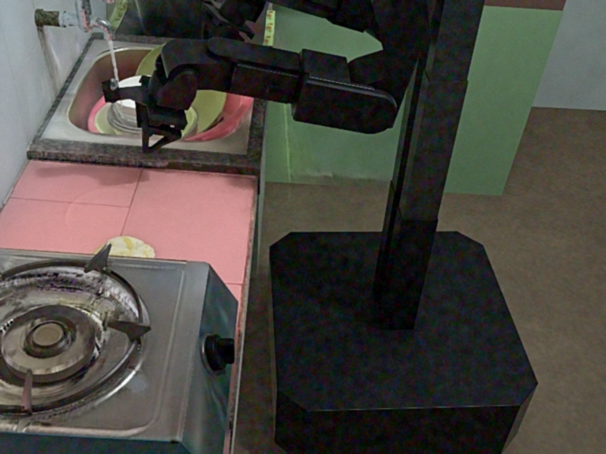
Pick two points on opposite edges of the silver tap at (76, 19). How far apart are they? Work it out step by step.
True size ≈ 13.6 cm
Endpoints: (34, 11), (111, 27)
Size in the image = √((111 - 34)² + (27 - 11)²) = 79 px
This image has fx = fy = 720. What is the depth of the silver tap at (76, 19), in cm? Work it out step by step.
Distance = focal length × true size / size in the image = 720 × 13.6 / 79 = 123.9 cm
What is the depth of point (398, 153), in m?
1.573
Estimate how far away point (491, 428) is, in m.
1.654
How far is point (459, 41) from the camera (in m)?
1.275
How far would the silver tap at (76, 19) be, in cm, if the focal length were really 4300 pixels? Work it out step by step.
Distance = focal length × true size / size in the image = 4300 × 13.6 / 79 = 740.3 cm
